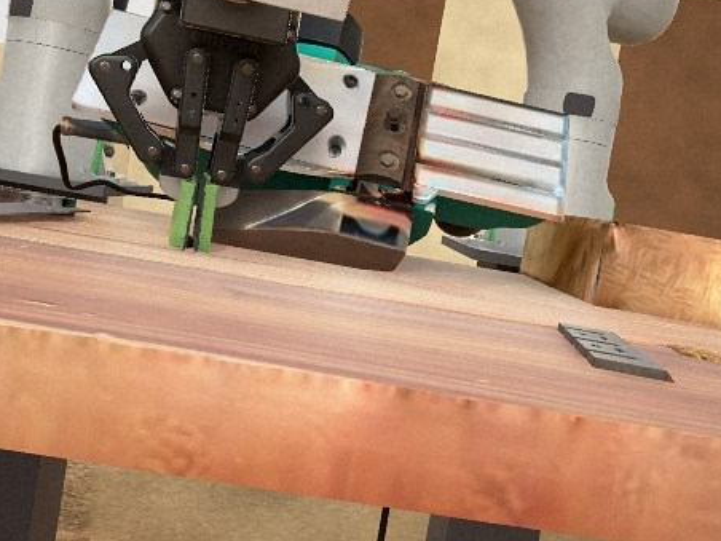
farther from lens, the spot at pixel <535, 130> or the grey slotted blade at <590, 348>: The spot at pixel <535, 130>.
farther from lens, the spot at pixel <7, 462> or the spot at pixel <246, 115>: The spot at pixel <7, 462>.
farther from lens, the spot at pixel <683, 280> or the spot at pixel <228, 51>: The spot at pixel <683, 280>.
farther from lens, the spot at pixel <613, 8> or the spot at pixel <150, 112>: The spot at pixel <613, 8>.
